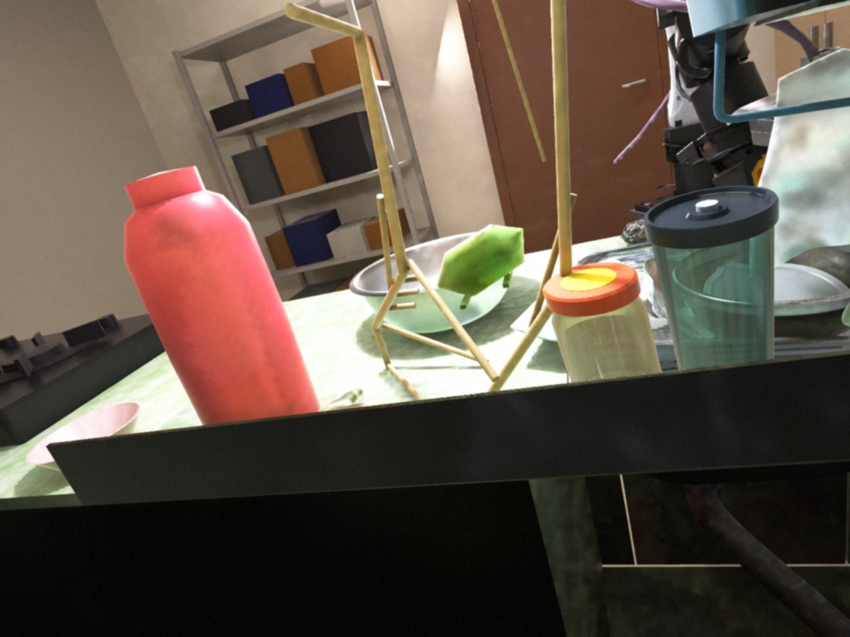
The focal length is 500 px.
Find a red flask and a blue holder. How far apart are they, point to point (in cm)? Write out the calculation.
Red flask: pixel (178, 237), depth ≈ 43.9 cm
Blue holder: pixel (718, 15), depth ≈ 27.9 cm
Difference in the image plane ≈ 39.0 cm
Depth difference = 43.9 − 27.9 = 16.0 cm
Total distance = √(difference in the image plane² + depth difference²) = √(39.0² + 16.0²) = 42.2 cm
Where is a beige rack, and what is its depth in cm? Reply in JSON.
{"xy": [300, 15], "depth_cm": 30.0}
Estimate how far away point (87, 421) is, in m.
0.661
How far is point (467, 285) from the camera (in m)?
0.345
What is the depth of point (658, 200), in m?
0.913
